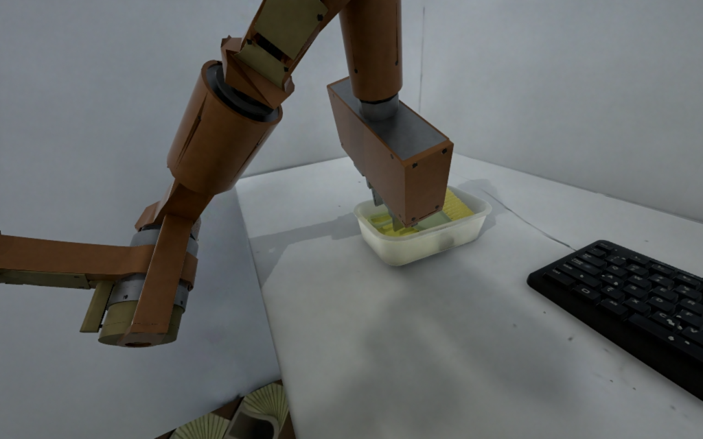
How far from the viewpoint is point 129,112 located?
23.00 inches

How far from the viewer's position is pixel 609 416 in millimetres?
195

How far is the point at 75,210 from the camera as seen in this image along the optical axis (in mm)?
614

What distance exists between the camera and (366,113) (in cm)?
23.5

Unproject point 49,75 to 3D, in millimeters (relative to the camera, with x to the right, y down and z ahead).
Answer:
(-577, -275, 513)

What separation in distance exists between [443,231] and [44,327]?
995mm

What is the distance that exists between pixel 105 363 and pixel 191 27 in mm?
942

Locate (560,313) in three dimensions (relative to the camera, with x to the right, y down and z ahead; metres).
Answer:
(0.215, 0.097, 0.276)

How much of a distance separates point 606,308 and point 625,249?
0.418ft

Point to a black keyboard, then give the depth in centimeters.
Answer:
[631,302], 25.6 centimeters

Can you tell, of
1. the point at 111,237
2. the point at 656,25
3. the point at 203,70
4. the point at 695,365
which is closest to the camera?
the point at 203,70

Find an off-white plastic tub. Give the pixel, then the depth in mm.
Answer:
[465,228], 363 mm

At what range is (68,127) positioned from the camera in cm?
55.4

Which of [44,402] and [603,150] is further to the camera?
[44,402]

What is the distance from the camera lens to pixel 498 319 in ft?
0.902

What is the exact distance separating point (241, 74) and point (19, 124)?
0.684m

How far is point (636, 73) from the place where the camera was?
1.365 ft

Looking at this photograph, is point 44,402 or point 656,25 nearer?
point 656,25

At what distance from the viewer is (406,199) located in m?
0.227
